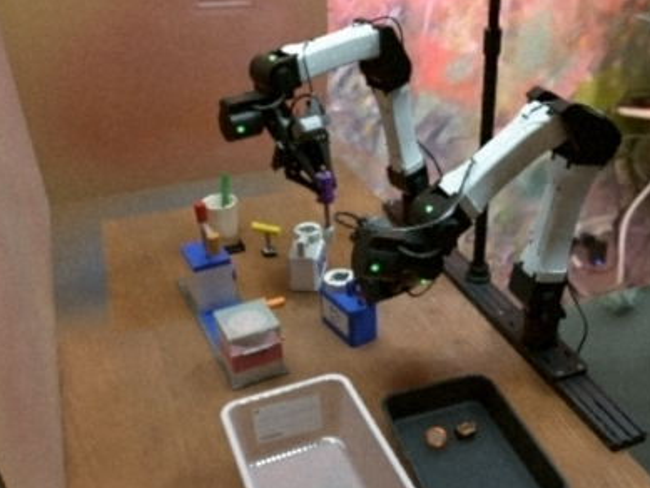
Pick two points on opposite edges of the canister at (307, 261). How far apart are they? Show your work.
Actual size ≈ 14.5 cm
Edges: (307, 222), (307, 292)
Size in the image = 292 − 222 = 70 px
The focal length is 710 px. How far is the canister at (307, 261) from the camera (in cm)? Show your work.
Distance = focal length × actual size ÷ size in the image = 710 × 14.5 ÷ 70 = 147.1 cm
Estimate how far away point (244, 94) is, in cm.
122.5
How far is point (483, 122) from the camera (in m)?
1.23
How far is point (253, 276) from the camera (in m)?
1.46
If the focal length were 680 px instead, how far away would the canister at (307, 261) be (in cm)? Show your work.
Distance = focal length × actual size ÷ size in the image = 680 × 14.5 ÷ 70 = 140.9 cm
